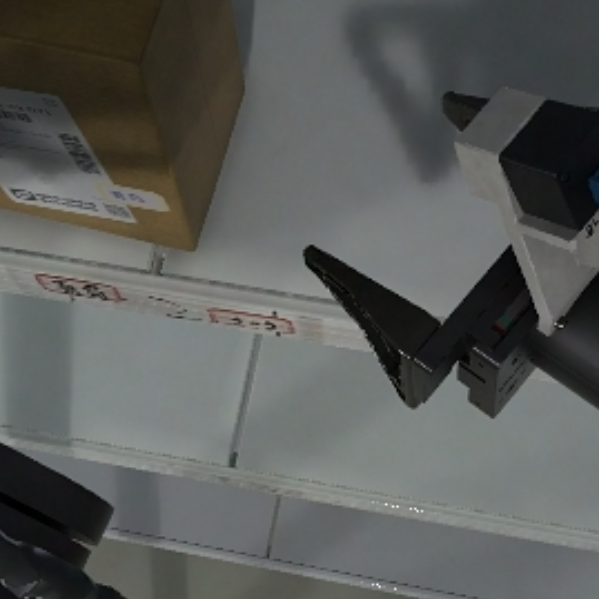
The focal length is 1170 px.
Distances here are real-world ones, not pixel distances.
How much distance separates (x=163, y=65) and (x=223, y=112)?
13.6cm

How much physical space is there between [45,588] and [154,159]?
13.13 inches

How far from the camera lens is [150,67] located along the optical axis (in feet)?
1.552

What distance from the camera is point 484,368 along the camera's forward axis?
44.7cm

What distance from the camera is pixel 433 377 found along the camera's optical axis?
0.442 metres

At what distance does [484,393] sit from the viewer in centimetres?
47.0

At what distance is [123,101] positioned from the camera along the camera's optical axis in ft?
1.601

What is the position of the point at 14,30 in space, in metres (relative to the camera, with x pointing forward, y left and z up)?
(0.465, 0.115, 0.109)

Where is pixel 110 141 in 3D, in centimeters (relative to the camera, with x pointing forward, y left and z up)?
(52.8, 8.6, 7.2)

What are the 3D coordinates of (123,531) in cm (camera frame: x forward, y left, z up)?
(166.9, 25.3, -33.3)

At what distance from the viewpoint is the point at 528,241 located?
41.5cm

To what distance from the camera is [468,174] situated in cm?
40.9

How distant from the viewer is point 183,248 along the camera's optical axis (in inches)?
24.96

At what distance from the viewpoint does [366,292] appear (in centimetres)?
46.6
